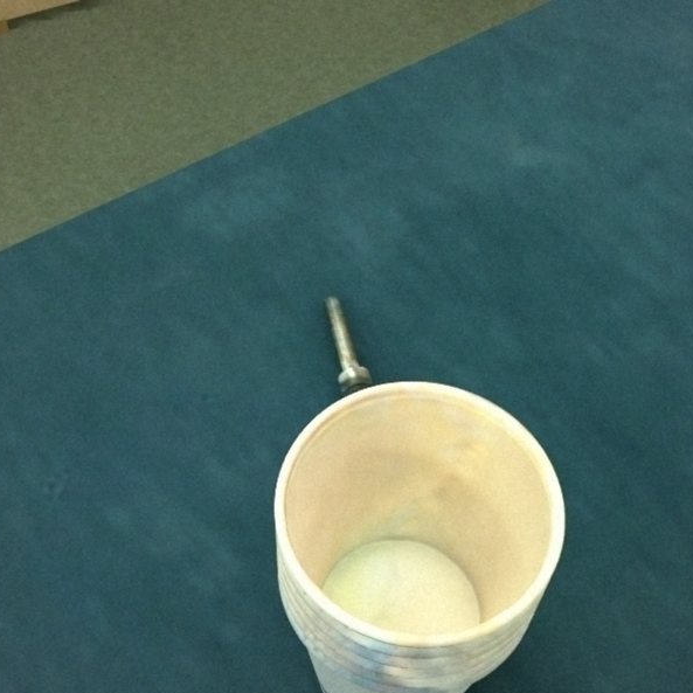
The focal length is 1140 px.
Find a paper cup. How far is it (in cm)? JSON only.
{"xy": [368, 486], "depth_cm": 34.6}
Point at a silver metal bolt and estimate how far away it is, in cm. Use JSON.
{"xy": [357, 376], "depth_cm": 44.6}
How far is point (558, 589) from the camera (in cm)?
41.4
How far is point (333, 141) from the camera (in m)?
0.53
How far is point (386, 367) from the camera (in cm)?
46.3
